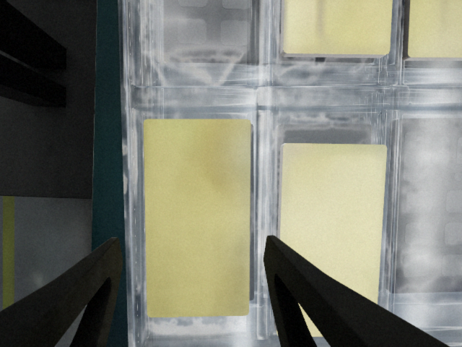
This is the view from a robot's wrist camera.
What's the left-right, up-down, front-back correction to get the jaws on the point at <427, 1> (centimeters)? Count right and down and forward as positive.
[11.7, -9.2, 6.9]

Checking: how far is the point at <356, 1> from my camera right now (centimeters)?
12.9

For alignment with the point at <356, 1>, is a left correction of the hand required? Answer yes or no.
No.

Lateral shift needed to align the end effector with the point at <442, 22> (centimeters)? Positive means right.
12.6

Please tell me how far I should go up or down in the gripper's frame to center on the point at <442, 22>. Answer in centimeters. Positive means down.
-8.3

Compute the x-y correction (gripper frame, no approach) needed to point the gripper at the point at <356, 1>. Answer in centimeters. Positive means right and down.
[8.1, -9.2]

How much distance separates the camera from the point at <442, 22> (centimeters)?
13.0

